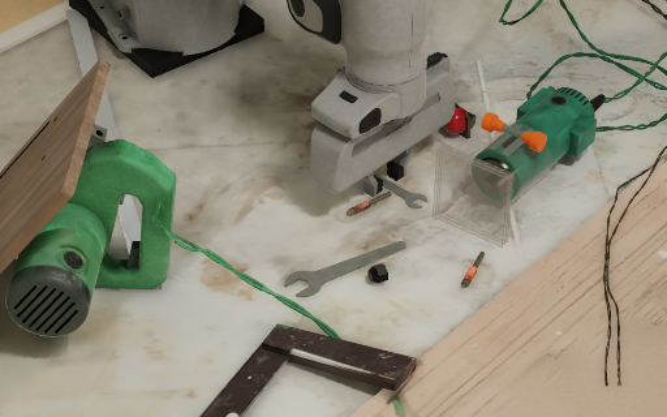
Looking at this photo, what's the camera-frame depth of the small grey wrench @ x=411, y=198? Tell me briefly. Depth: 6.3 feet.
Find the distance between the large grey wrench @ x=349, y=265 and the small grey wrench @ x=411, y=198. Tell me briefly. Roughly 0.4 feet.
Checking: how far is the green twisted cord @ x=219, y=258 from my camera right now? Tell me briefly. It's about 5.7 feet away.
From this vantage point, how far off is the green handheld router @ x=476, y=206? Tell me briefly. 6.1 feet from the camera.
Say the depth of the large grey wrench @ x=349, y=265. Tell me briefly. I'd estimate 6.0 feet.
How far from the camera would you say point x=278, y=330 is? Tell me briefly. Approximately 5.7 feet.
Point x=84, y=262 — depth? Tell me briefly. The camera is 5.5 feet from point x=84, y=262.
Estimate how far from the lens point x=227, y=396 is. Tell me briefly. Point x=227, y=396 sits about 5.5 feet away.
